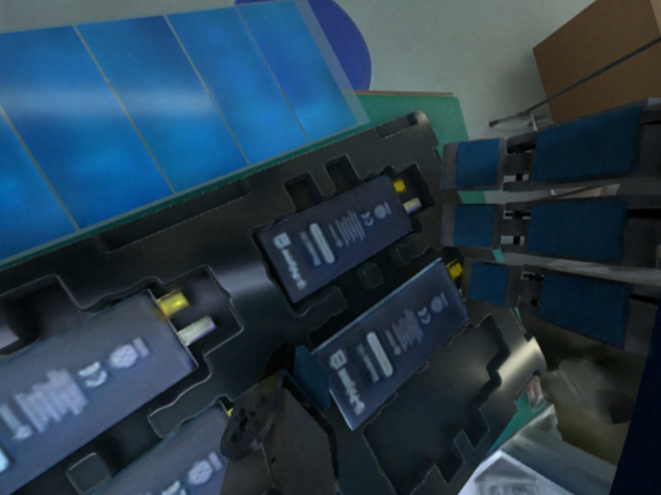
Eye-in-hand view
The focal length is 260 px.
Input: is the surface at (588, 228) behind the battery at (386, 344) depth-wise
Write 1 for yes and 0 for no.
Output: 0
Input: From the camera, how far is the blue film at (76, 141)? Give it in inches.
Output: 4.9
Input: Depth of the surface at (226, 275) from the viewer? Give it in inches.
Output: 4.9
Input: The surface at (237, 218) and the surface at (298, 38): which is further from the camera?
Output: surface at (298, 38)
